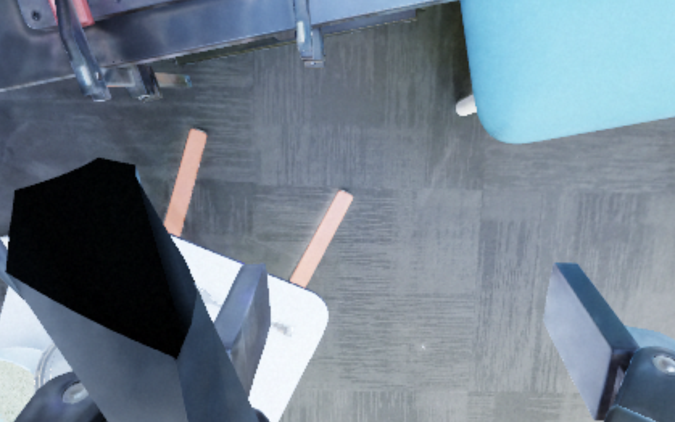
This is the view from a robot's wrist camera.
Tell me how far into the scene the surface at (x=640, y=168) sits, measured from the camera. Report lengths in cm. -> Approximately 121.0 cm.
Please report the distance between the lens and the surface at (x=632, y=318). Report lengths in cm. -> The camera is 132.1 cm from the surface at (x=632, y=318).
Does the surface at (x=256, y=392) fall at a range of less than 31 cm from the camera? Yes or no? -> No.
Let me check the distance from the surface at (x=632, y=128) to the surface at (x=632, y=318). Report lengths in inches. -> My estimate is 21.4 in.
